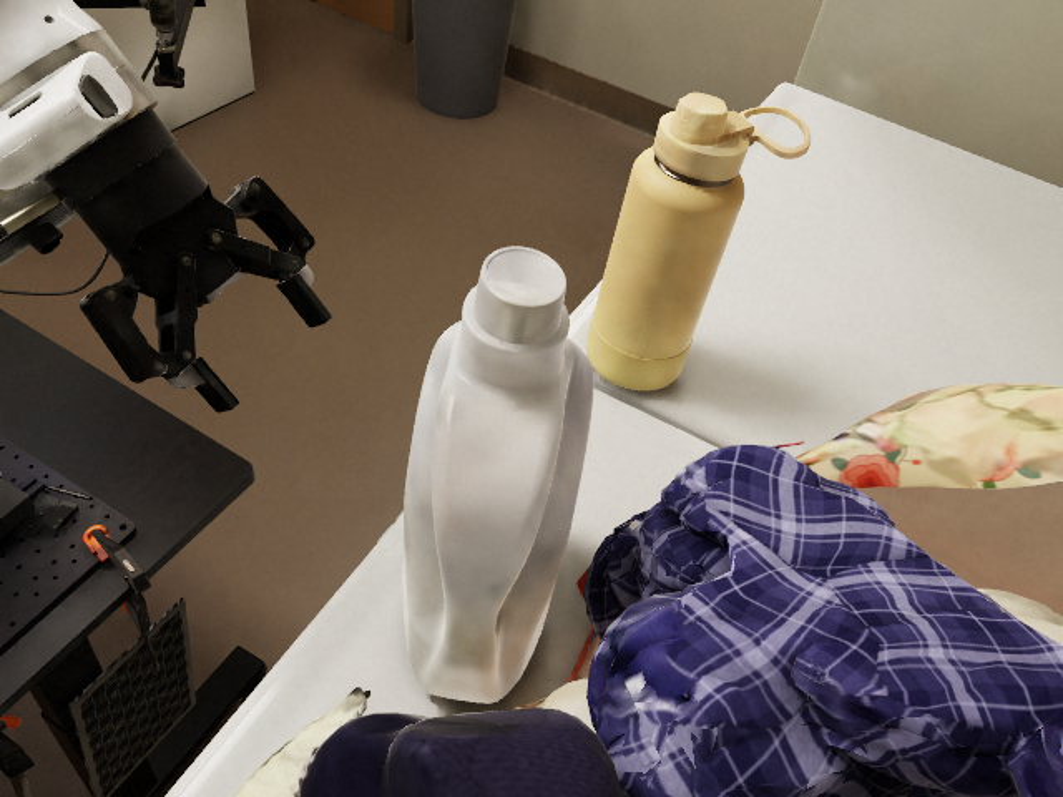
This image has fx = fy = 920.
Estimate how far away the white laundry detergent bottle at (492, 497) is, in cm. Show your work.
Physical size: about 9.9 cm
Opposite edges: (405, 481), (574, 512)
Size in pixels = sqrt((574 - 405)^2 + (512 - 481)^2) = 172 px
Distance = focal length * physical size / size in pixels = 920 * 9.9 / 172 = 53.0 cm
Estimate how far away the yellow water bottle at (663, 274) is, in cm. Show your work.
Physical size: about 9.0 cm
Opposite edges: (607, 257), (710, 290)
Size in pixels = sqrt((710 - 607)^2 + (290 - 257)^2) = 108 px
Distance = focal length * physical size / size in pixels = 920 * 9.0 / 108 = 76.7 cm
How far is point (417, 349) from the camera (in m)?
2.437
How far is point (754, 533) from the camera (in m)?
0.486
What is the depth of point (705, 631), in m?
0.429
